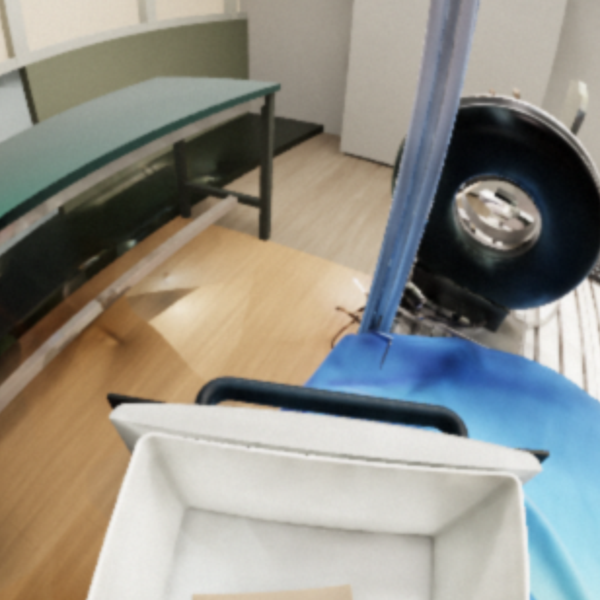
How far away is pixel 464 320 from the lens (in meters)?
0.443

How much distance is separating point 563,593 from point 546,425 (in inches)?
7.02

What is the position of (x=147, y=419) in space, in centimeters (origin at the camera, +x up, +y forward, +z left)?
(-4.2, 13.0, 5.5)

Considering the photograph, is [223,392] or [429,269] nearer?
[223,392]

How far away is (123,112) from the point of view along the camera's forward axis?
109.7 centimetres

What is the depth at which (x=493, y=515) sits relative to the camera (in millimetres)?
131

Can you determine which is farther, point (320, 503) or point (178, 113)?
point (178, 113)

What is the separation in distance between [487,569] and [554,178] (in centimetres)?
34.1

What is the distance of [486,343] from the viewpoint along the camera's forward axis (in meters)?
0.430

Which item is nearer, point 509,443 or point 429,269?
point 509,443

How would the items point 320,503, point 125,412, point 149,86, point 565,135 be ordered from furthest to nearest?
point 149,86
point 565,135
point 320,503
point 125,412

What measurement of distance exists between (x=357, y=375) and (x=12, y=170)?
97.3cm

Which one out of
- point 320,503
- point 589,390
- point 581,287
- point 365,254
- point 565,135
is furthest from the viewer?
point 365,254

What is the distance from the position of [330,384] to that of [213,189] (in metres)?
1.613

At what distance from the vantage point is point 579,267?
0.349 meters

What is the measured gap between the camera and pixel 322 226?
1980 mm

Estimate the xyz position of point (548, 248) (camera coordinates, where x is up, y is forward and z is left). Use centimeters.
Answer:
(6.3, 35.9, -25.8)

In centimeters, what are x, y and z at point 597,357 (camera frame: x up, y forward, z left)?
(-5.8, 44.8, -41.9)

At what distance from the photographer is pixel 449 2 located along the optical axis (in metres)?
0.198

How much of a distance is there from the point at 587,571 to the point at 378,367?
11.68 inches

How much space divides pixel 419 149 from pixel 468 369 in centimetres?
22.9

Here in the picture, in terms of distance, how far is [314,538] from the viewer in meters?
0.176

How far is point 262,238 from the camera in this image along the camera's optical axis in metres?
1.849
